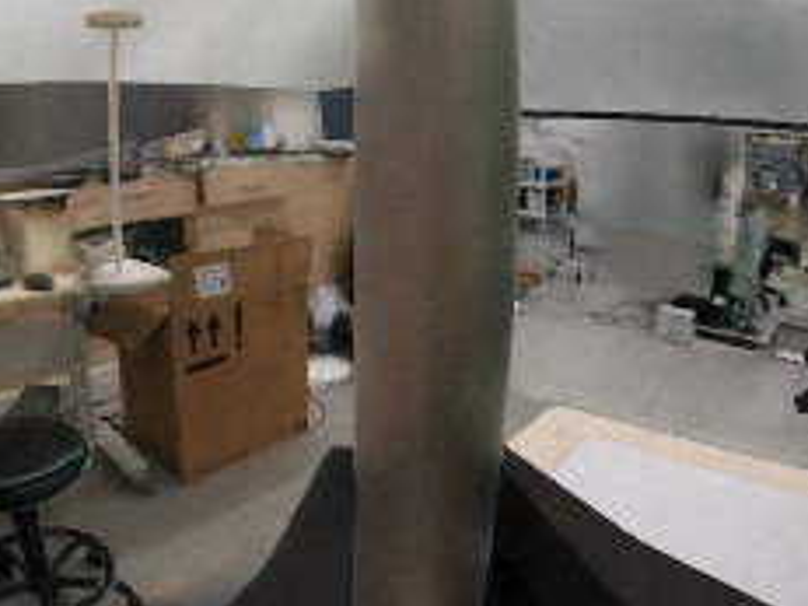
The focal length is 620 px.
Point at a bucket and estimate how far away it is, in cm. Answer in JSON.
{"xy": [22, 236], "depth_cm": 140.3}
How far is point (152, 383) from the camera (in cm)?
173.0
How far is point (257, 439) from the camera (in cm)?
188.1
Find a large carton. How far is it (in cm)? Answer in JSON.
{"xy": [201, 376], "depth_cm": 167.6}
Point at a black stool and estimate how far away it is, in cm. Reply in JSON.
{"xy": [1, 481], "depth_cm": 89.4}
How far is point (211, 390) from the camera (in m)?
1.713
